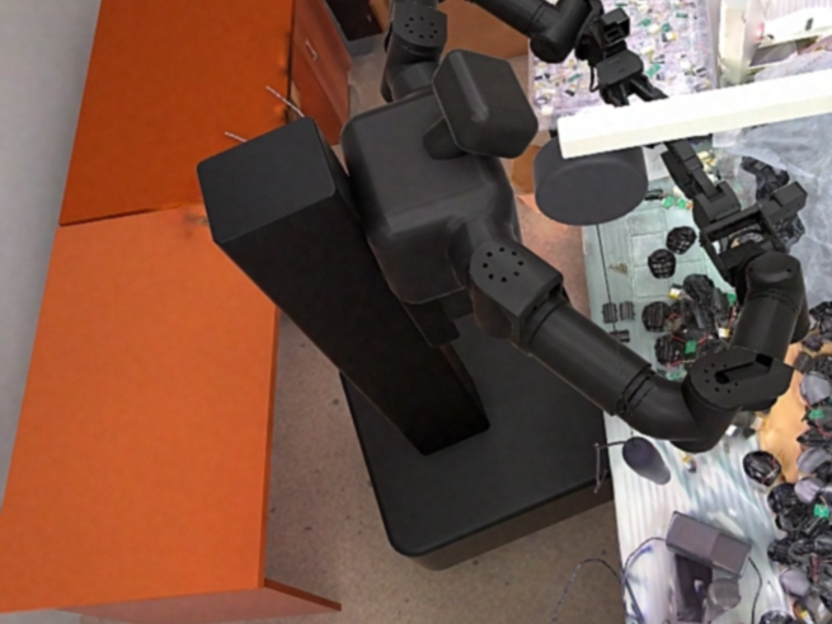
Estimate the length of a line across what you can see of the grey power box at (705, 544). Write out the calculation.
Physical span ≈ 13.1 cm
Edges: (668, 528), (747, 562)
Span in the image = sqrt((747 - 668)^2 + (562 - 528)^2) = 86 px
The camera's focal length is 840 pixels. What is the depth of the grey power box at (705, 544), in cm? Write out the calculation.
Distance = focal length * physical span / span in the image = 840 * 13.1 / 86 = 128.0 cm
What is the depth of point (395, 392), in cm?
165.9
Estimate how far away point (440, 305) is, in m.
1.397
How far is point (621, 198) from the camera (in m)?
0.592
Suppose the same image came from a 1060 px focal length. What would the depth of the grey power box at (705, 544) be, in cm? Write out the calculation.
Distance = focal length * physical span / span in the image = 1060 * 13.1 / 86 = 161.5 cm
